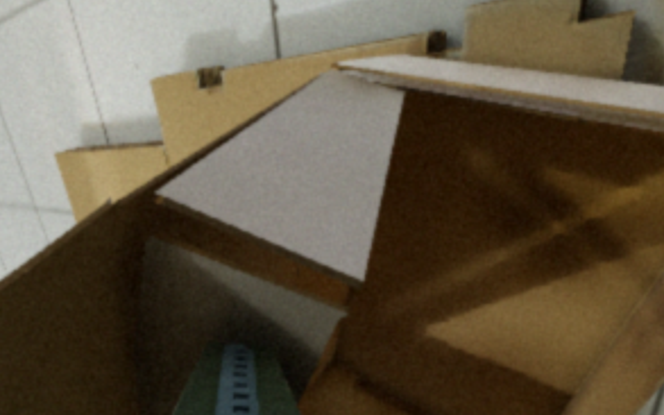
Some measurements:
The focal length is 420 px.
<question>From the spot at [533, 157], how far is the spot at [644, 395] (centimeters)? Roughly is fine. Just the number.</question>
<answer>15</answer>
<question>Could you estimate how far the spot at [96, 348] is from the camera (centimeters)? Roughly is fine. Just the number.</question>
<answer>7</answer>
<question>depth check: the spot at [458, 257] beyond the spot at [205, 320]?</question>
<answer>Yes</answer>
<question>Would you say the spot at [615, 221] sits under 20 centimeters away from the camera?</question>
<answer>No</answer>
<question>How far is the spot at [644, 395] from me, looking through this camera (centimeters)? Roughly is fine. Just the number.</question>
<answer>22</answer>
